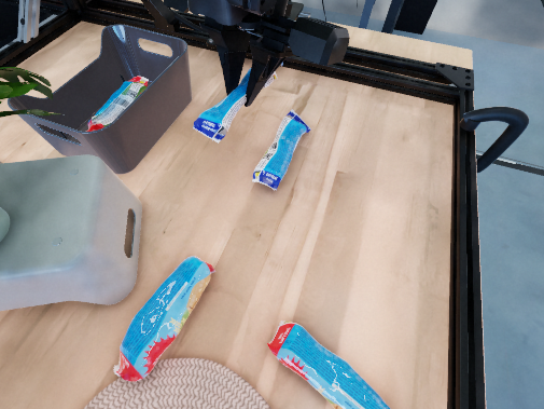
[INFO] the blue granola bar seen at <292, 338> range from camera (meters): 0.257
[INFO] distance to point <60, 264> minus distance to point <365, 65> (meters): -0.295
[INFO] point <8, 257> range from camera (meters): 0.220
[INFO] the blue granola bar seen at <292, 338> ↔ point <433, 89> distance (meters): 0.429
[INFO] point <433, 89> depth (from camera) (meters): 0.456
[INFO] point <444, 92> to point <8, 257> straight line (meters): 0.569
